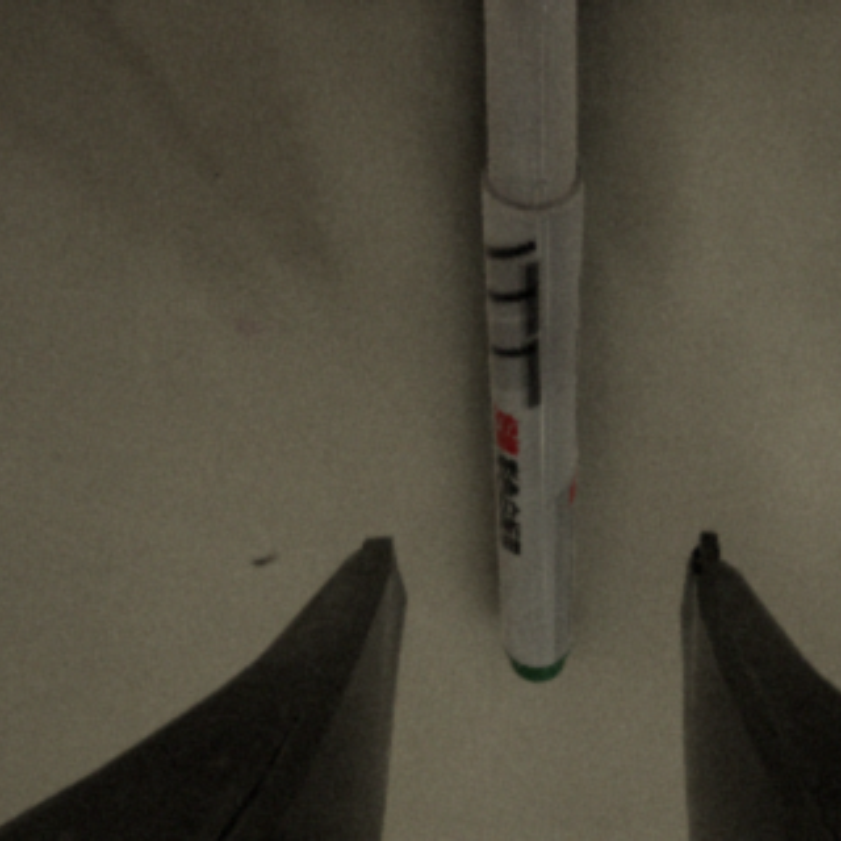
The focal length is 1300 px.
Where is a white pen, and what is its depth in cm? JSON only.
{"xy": [542, 103], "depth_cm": 11.5}
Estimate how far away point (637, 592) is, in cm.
20.0
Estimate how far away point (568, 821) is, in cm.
27.5
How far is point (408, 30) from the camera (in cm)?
11.9
